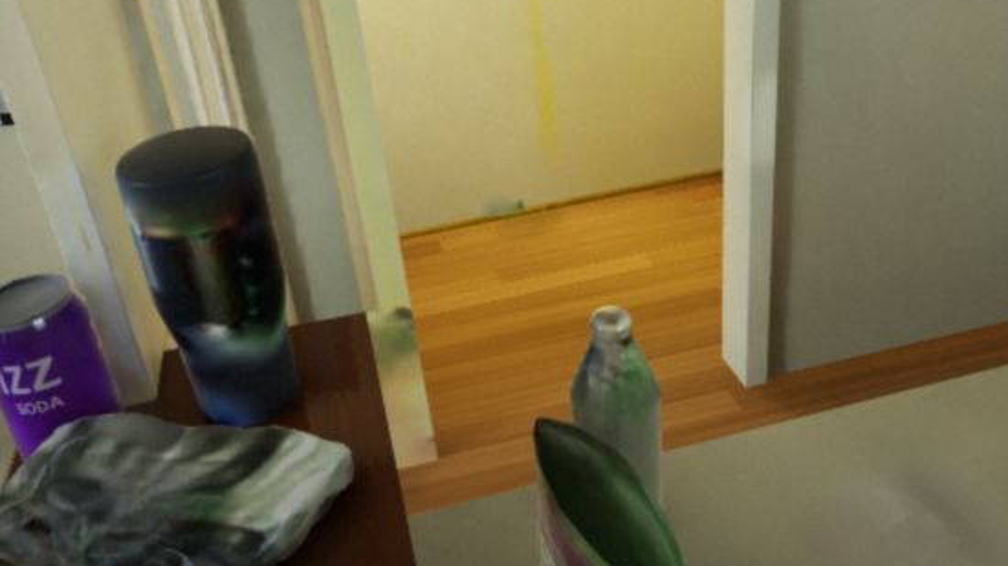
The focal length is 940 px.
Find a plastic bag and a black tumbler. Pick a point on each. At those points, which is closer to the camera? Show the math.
Plastic bag: pixel (134, 489), depth ~ 48.8 cm
Black tumbler: pixel (197, 171), depth ~ 54.0 cm
Comparison: 48.8 < 54.0
Closer: plastic bag
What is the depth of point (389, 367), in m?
2.006
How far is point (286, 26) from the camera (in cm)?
166.6
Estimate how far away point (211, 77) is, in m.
1.656
